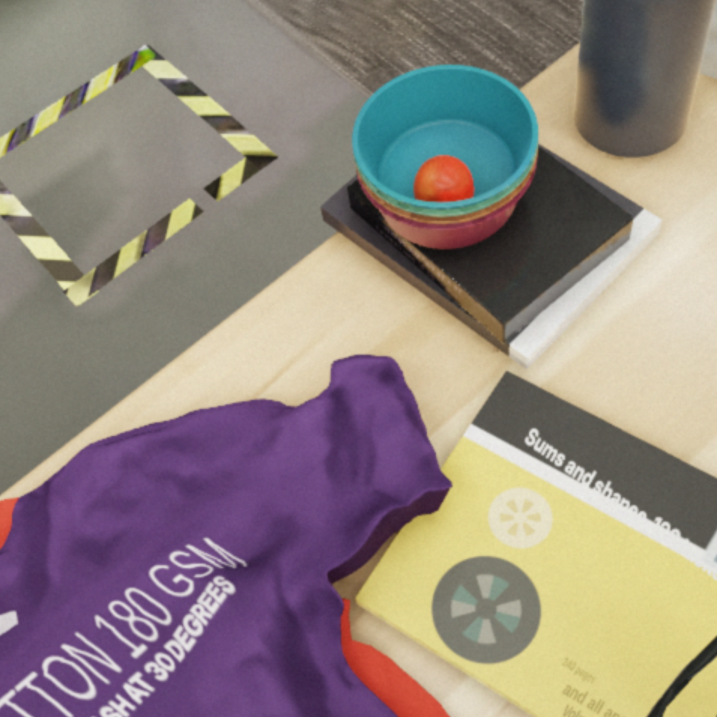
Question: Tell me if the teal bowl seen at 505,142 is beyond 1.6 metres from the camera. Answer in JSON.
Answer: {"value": false}

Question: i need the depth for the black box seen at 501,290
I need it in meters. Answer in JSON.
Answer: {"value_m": 0.751}

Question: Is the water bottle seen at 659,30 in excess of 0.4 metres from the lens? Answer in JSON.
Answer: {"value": true}

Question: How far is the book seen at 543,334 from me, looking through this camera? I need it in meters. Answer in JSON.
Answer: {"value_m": 0.762}

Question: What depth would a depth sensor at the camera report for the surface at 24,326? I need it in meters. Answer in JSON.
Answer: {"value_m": 2.075}

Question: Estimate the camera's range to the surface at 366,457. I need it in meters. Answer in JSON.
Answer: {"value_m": 0.694}

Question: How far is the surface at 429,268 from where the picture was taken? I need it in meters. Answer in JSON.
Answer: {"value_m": 0.781}

